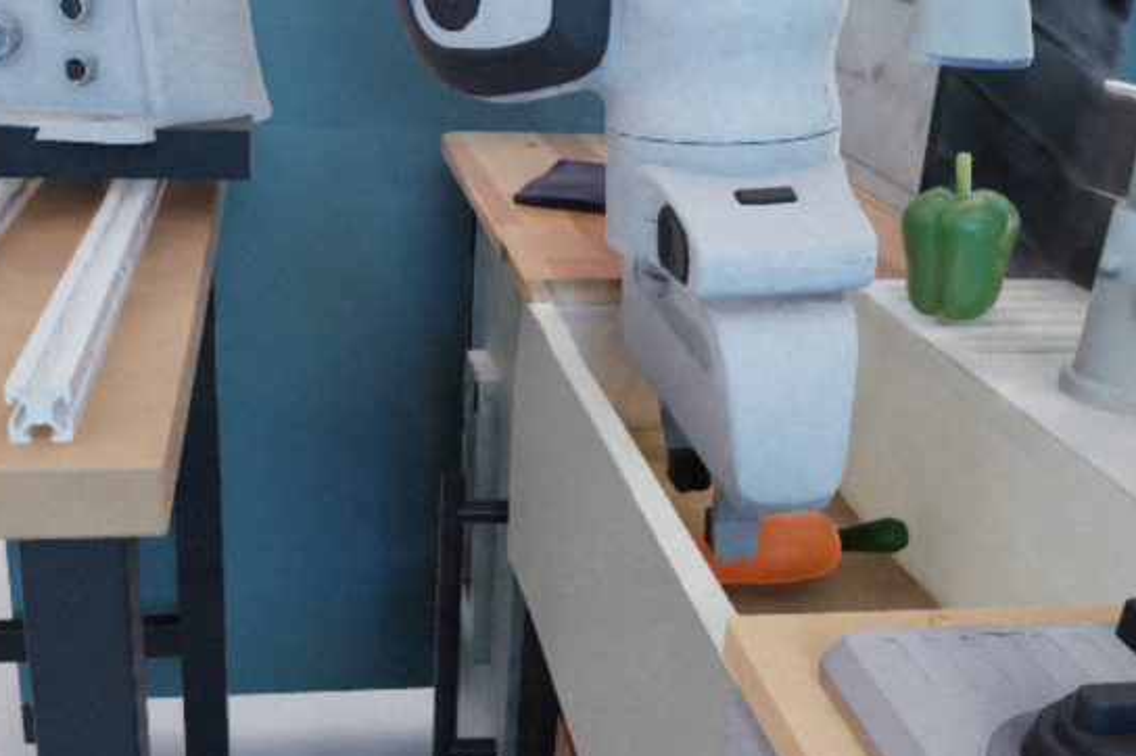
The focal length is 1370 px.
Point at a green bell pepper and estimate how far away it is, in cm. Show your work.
Location: (961, 245)
Edge pixels: (908, 297), (1006, 199)
Size in the image = √((1006 - 908)² + (297 - 199)²) = 139 px
True size ≈ 5.8 cm
Distance = focal length · true size / size in the image = 1370 · 5.8 / 139 = 57.2 cm
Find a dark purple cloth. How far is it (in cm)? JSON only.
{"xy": [589, 182], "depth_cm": 83.1}
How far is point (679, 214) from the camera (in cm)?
47.1
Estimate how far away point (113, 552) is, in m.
0.453
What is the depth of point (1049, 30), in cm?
64.7
